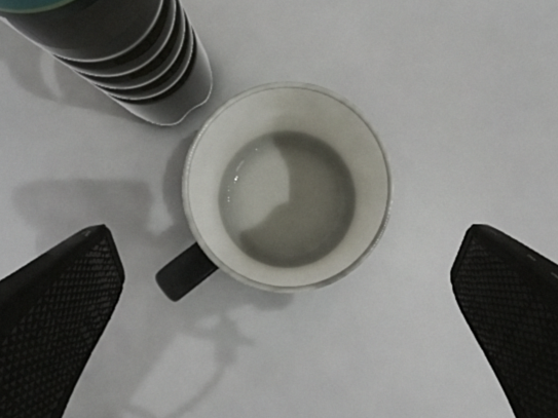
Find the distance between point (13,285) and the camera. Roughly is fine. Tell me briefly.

Point (13,285) appears at a camera distance of 7 centimetres.

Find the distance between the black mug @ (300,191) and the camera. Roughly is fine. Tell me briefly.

The black mug @ (300,191) appears at a camera distance of 21 centimetres.

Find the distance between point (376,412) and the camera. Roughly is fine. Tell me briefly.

Point (376,412) appears at a camera distance of 21 centimetres.

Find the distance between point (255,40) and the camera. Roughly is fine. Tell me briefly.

Point (255,40) appears at a camera distance of 22 centimetres.

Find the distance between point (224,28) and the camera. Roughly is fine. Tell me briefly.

Point (224,28) appears at a camera distance of 22 centimetres.

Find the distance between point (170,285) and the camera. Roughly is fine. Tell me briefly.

Point (170,285) appears at a camera distance of 14 centimetres.

